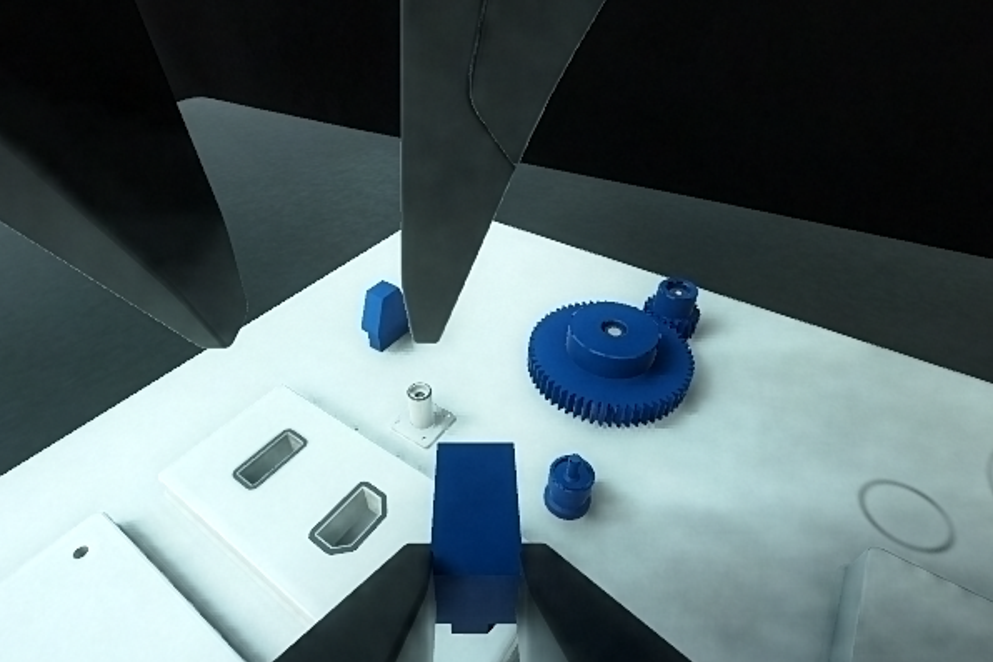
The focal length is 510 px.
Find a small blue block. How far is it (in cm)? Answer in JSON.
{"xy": [384, 312], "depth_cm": 20.1}
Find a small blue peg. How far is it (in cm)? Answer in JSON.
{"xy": [563, 471], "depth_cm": 15.3}
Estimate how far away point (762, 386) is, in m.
0.195
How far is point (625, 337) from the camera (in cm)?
18.6
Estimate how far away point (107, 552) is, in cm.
14.1
